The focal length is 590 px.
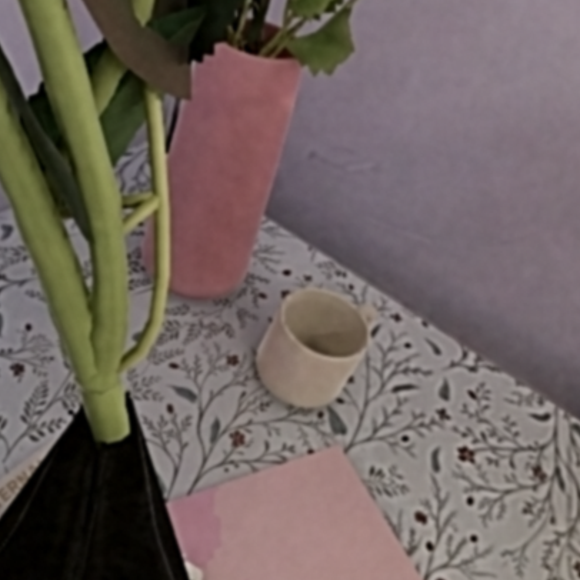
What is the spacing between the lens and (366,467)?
1.908 feet

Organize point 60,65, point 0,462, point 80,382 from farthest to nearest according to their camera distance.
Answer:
point 0,462
point 80,382
point 60,65

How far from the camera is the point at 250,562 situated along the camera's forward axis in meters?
0.476

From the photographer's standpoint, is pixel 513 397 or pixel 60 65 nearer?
pixel 60 65

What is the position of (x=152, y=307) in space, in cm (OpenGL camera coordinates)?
(-1.9, -0.2, -7.7)

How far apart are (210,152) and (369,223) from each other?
0.333 m

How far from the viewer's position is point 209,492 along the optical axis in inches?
19.83

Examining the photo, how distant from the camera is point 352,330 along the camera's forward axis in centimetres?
61.3

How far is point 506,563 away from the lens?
56.3 centimetres

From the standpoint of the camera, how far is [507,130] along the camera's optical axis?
0.675 meters

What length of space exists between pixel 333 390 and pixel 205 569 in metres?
0.206

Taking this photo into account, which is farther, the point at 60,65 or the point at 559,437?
the point at 559,437

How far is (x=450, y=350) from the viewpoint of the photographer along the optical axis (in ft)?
2.412

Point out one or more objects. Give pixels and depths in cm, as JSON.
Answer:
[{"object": "cream mug", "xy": [303, 350], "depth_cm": 54.5}]

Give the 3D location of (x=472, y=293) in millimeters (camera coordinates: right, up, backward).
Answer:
(221, -5, -794)

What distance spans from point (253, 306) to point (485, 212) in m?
0.289

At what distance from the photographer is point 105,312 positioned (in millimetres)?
74

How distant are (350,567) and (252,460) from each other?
11.8 centimetres
